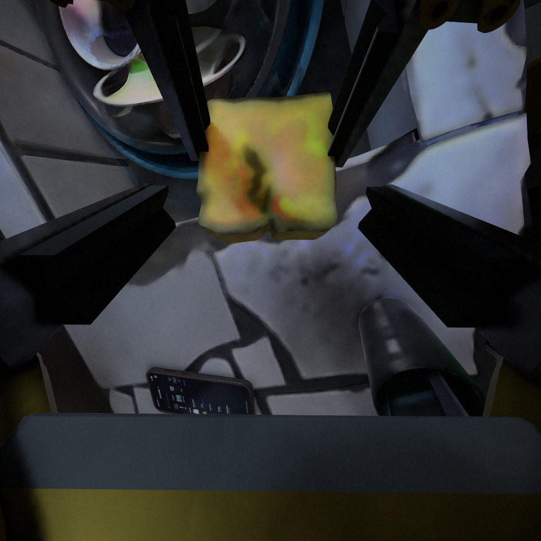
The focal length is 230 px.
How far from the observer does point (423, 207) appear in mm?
81

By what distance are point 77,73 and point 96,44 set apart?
0.191ft

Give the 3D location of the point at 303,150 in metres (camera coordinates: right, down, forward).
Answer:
(0.019, -0.072, 0.140)

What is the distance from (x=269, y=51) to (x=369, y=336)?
1.221 feet

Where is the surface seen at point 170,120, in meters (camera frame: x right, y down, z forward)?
(-0.170, -0.254, 0.386)

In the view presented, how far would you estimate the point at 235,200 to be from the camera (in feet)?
0.442

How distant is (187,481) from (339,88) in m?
0.467

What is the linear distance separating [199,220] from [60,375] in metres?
0.425

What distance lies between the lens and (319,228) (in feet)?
0.444

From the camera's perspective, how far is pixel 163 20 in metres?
0.078

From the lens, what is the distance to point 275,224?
133 mm

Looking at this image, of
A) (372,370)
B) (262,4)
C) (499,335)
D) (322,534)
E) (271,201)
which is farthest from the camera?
(262,4)

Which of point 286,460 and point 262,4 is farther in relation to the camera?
point 262,4

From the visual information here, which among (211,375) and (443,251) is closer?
(443,251)

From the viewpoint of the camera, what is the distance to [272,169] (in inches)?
5.49

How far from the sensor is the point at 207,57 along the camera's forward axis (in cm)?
34.0

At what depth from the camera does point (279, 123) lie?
0.460 ft

